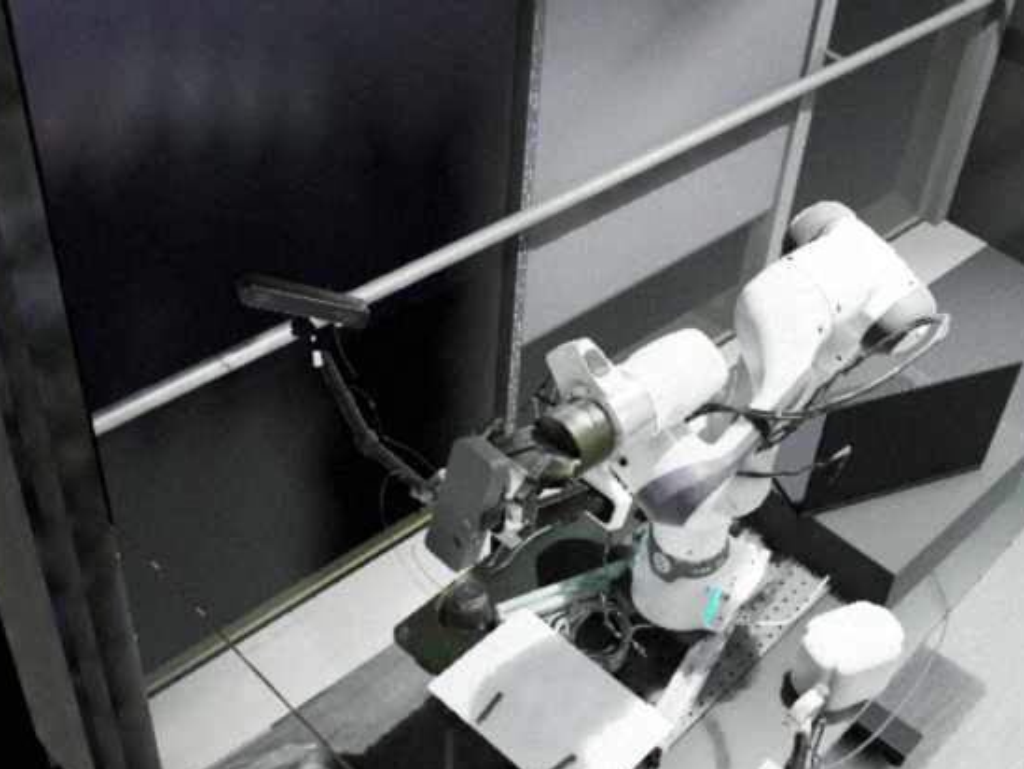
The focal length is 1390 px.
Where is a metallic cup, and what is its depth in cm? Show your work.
Location: (472, 590)
Edges: (469, 578), (469, 632)
Apparent span = 632 - 578 = 54 px
Actual span ≈ 8.3 cm
Distance = focal length * actual span / apparent span = 1390 * 8.3 / 54 = 213.6 cm
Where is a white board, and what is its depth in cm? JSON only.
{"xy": [571, 760], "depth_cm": 193.0}
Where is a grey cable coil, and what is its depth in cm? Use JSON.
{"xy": [569, 628], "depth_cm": 214.3}
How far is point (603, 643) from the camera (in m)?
2.135
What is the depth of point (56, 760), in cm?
273.5
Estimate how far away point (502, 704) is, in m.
1.990
